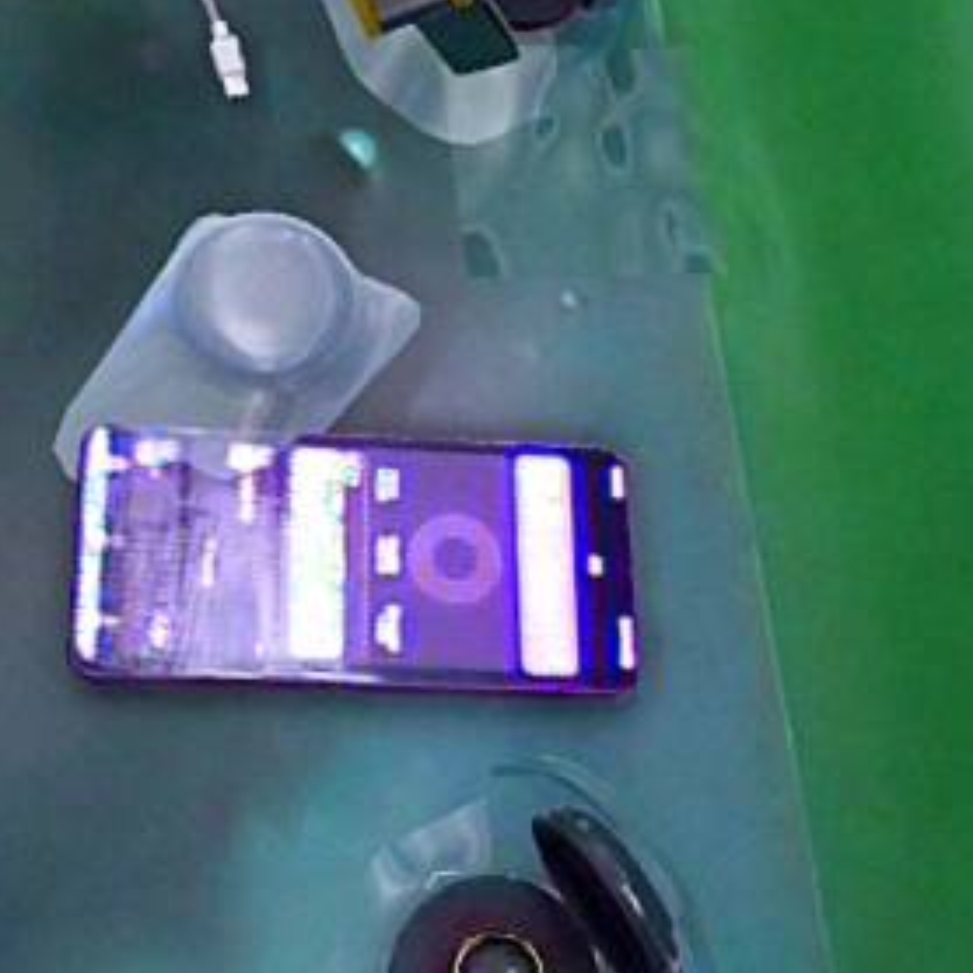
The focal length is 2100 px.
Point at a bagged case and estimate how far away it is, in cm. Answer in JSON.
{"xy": [278, 372], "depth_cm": 62.1}
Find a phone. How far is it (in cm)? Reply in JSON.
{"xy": [498, 617], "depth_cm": 61.6}
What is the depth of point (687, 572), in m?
0.643
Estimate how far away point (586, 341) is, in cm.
67.3
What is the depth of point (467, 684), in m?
0.606
